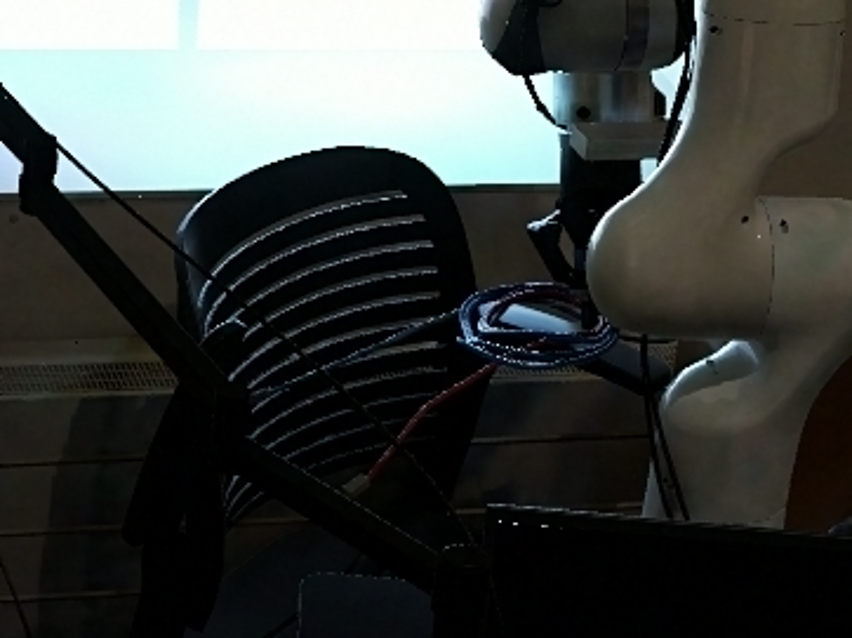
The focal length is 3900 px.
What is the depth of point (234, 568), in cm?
390.2
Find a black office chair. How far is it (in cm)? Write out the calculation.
Location: (356, 175)
Opposite edges: (300, 153), (342, 333)
Size in pixels = √((342 − 300)² + (333 − 153)²) = 185 px
Actual size ≈ 18.0 cm
Distance = focal length × actual size / size in pixels = 3900 × 18.0 / 185 = 379.5 cm
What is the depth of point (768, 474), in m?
2.990
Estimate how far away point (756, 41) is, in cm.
287.1
